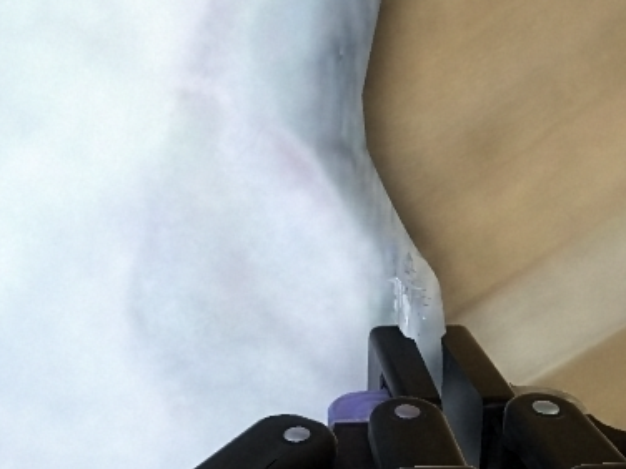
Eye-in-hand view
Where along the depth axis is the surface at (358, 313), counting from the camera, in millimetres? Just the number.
168
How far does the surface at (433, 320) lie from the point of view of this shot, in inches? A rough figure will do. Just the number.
6
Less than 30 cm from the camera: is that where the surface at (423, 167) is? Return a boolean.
true
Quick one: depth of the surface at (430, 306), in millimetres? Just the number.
156
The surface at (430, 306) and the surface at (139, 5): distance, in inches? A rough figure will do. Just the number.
3
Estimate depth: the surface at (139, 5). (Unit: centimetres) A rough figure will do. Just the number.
16
